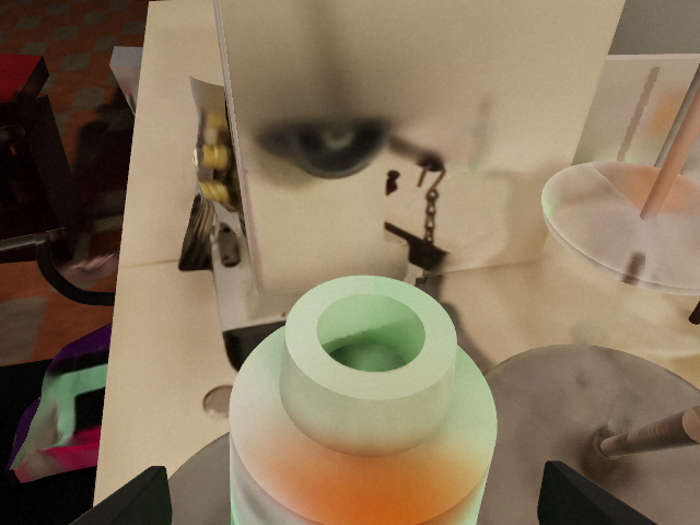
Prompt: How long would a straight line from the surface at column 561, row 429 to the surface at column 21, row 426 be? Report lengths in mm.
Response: 731 mm

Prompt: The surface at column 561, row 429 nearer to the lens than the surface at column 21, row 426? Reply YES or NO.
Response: YES

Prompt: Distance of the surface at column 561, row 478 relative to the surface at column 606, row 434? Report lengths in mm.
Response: 121 mm

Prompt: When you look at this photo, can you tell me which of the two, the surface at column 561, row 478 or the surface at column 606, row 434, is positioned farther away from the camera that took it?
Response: the surface at column 606, row 434

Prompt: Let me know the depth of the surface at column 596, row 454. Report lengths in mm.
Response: 199 mm

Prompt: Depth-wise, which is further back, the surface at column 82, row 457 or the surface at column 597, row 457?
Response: the surface at column 82, row 457

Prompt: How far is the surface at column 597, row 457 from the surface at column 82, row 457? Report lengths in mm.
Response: 681 mm

